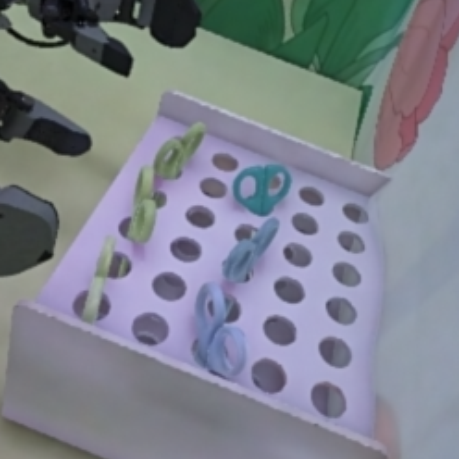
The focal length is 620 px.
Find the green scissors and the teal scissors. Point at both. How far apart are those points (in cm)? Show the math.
Green scissors: pixel (174, 161), depth ≈ 53.6 cm
Teal scissors: pixel (260, 174), depth ≈ 53.3 cm
Gap in the image plane ≈ 7.4 cm
Depth gap = 53.6 − 53.3 = 0.3 cm
Straight-line distance = √(gap in the image plane² + depth gap²) = √(7.4² + 0.3²) = 7.4 cm
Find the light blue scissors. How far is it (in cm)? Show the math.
Position in the image: (211, 348)
Edge pixels: (222, 294), (222, 375)
Apparent size = 375 − 294 = 81 px
Real size ≈ 5.1 cm
Distance from the camera = focal length × real size ÷ apparent size = 620 × 5.1 ÷ 81 = 39.0 cm
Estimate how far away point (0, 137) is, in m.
0.377
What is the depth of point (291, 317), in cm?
46.9
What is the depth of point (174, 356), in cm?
41.7
